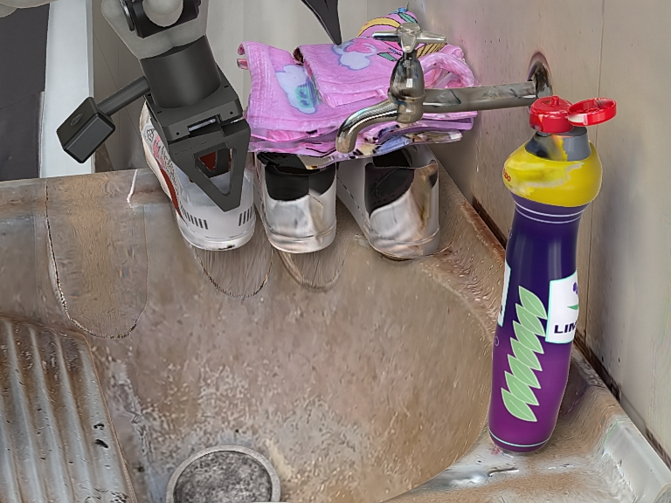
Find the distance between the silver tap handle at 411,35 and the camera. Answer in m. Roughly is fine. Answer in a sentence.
The camera is separated from the silver tap handle at 411,35 by 1.3m.
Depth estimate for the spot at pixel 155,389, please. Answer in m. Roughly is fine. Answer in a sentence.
The range from the camera to the spot at pixel 155,389 is 1.6m.
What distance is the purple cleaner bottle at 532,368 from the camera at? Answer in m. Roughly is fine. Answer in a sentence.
In camera coordinates, the purple cleaner bottle at 532,368 has a depth of 1.2m.
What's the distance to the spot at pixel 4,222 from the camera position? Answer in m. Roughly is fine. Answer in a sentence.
The photo places the spot at pixel 4,222 at a depth of 1.6m.
